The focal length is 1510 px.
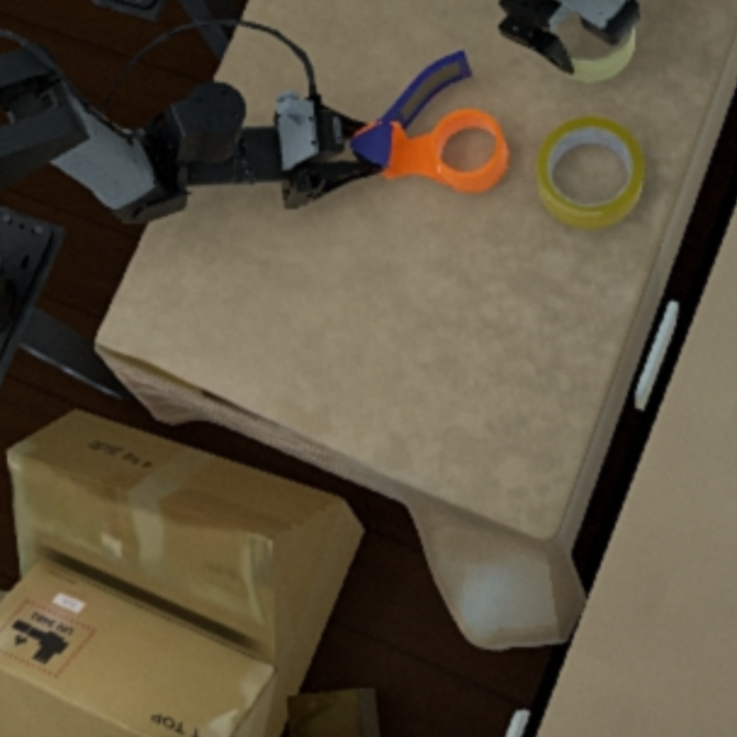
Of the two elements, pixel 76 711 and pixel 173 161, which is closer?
pixel 173 161

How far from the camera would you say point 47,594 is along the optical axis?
1732mm

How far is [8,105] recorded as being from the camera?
124.7cm

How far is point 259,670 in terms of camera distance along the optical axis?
1.70m

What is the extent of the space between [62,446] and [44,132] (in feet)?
2.01

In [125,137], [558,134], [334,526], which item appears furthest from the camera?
[334,526]

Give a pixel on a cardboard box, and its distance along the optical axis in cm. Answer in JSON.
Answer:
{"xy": [229, 524], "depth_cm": 163.7}

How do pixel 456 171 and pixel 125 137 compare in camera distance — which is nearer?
pixel 125 137

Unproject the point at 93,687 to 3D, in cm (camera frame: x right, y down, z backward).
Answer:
(-29.4, 33.9, -163.5)

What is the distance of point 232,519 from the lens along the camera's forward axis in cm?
164.7

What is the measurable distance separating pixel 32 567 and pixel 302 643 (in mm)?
332

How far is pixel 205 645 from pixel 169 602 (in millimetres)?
64

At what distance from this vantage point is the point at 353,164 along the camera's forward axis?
149.2 centimetres

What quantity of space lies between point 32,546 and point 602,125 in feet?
2.68

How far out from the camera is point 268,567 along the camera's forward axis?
64.68 inches

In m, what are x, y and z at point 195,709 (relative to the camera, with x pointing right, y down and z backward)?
(-0.185, 0.362, -1.640)

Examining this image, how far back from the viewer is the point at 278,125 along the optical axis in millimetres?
1473

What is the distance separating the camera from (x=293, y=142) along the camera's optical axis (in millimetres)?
1433
